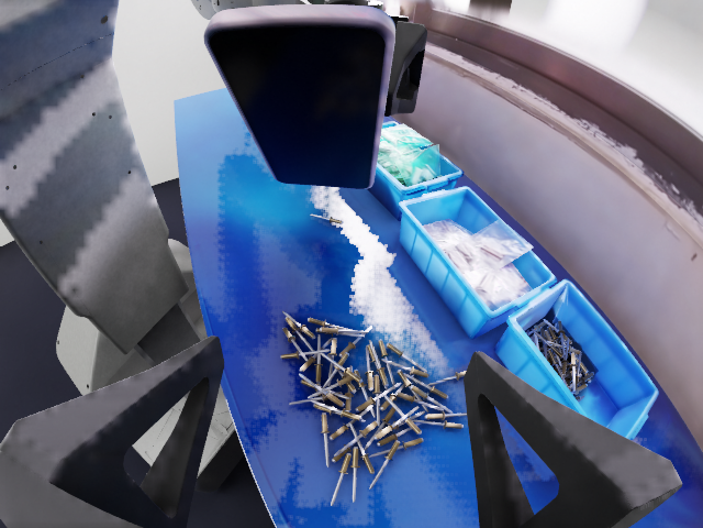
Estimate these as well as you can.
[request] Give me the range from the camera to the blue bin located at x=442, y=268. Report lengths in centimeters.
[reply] 29.6 centimeters
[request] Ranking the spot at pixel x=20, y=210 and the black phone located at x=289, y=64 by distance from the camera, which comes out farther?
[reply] the spot at pixel x=20, y=210
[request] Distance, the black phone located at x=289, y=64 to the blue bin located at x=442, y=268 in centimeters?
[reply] 22.2 centimeters
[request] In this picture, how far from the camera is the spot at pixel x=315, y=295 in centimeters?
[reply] 31.1 centimeters
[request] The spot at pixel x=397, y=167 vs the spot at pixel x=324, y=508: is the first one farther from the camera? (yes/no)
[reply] yes
